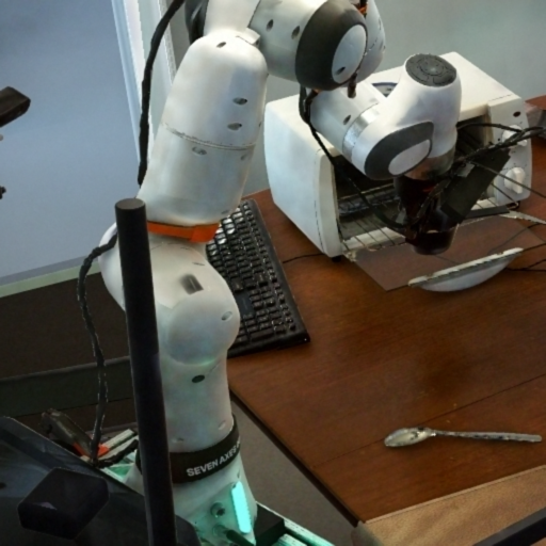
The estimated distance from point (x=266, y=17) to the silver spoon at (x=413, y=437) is 0.68m.
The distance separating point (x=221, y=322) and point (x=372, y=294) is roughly 0.82m.
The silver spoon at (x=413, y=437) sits 2.45m from the camera.
